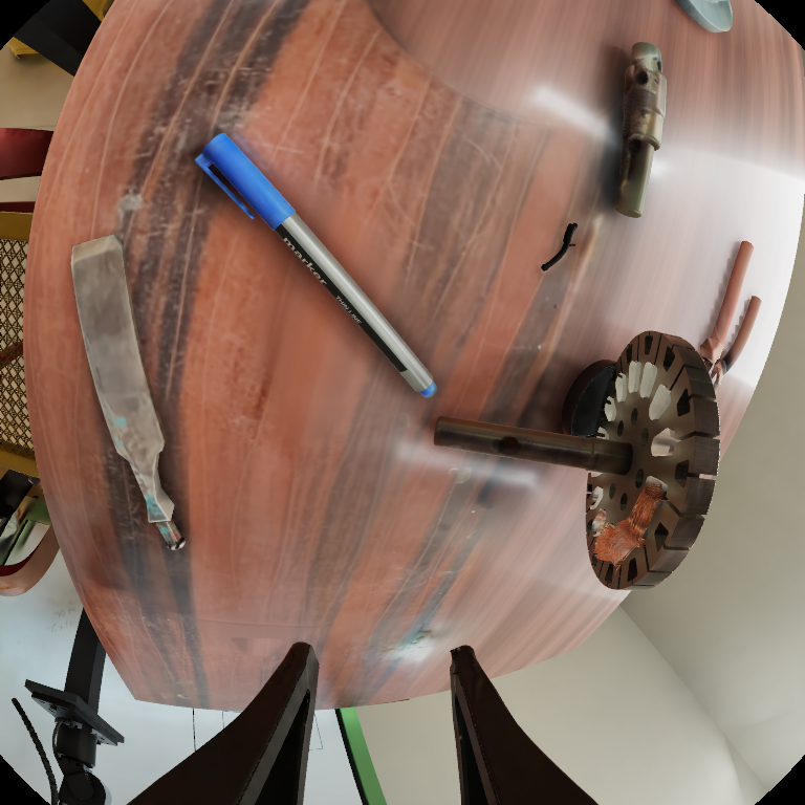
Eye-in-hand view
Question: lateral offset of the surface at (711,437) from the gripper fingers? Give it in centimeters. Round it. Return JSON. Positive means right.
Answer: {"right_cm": 12}

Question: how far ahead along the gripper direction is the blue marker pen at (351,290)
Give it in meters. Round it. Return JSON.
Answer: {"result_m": 0.08}

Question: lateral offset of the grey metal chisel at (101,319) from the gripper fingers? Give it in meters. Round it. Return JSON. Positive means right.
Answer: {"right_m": -0.12}

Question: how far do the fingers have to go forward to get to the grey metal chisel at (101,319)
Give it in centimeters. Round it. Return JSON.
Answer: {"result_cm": 6}

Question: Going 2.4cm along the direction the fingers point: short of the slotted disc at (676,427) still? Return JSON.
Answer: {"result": true}

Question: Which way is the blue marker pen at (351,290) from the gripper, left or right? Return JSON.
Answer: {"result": "left"}

